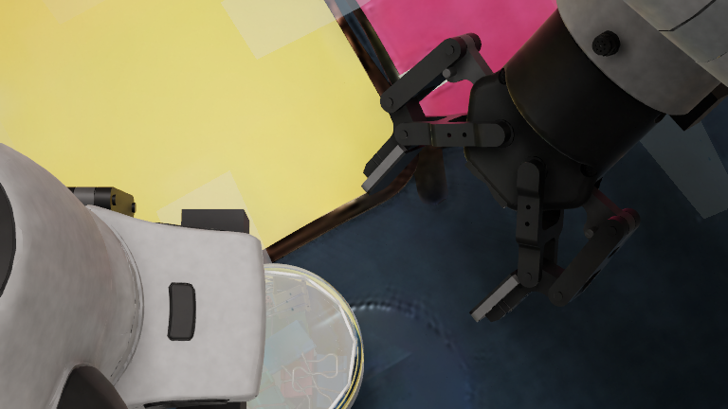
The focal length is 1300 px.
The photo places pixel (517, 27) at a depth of 33.0 inches.
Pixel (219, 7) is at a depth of 33.3 inches.
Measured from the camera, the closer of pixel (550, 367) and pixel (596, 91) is pixel (596, 91).
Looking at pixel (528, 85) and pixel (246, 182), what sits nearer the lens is pixel (528, 85).
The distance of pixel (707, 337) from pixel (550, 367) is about 3.9 inches.
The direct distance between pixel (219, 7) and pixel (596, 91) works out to 12.7 inches.
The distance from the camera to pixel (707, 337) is 31.3 inches.
